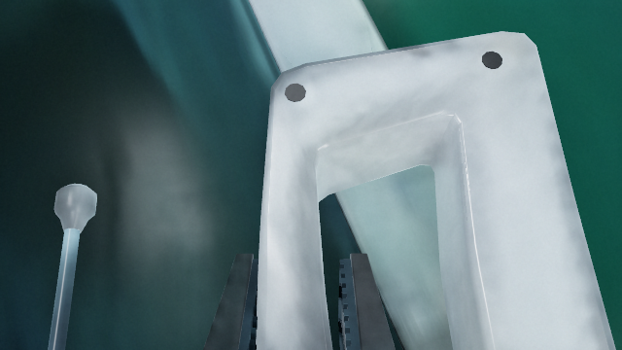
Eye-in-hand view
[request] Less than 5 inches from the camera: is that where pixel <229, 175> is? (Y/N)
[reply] N.
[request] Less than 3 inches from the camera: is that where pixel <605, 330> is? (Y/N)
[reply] N.
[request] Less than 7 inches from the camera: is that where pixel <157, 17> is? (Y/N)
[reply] N.
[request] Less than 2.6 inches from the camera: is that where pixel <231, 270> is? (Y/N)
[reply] N.
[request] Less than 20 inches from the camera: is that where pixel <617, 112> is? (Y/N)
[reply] Y.
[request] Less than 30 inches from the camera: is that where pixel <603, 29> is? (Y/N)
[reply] Y.
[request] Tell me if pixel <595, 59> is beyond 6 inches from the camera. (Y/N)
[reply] Y.
